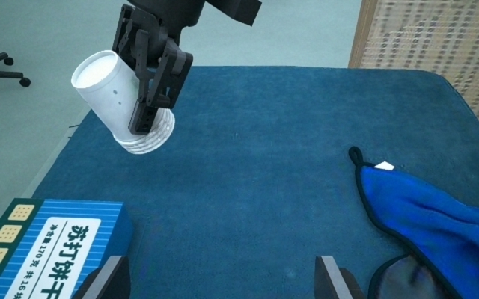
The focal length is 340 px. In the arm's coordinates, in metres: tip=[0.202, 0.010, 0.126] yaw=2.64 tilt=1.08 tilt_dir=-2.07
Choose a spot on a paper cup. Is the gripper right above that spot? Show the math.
Paper cup: pixel (156, 136)
Where the gripper would land: below the image
Error right in the image ≈ -0.086 m
Error up in the image ≈ 0.209 m
Image right, in the arm's axes = (cos(yaw), sin(yaw)) = (cos(2.64), sin(2.64)) = (-0.877, 0.481)
Image up, in the arm's axes = (-sin(yaw), cos(yaw)) = (-0.481, -0.877)
Move = error right × image right + error up × image up = -0.086 × (-0.877, 0.481) + 0.209 × (-0.481, -0.877) = (-0.025, -0.225) m
Target = tip + move = (0.202, 0.010) + (-0.025, -0.225) = (0.177, -0.215) m
Distance to move = √((-0.025)² + (-0.225)²) = 0.226 m
Lined up (within 0.02 m)? 0.226 ≥ 0.02, so no
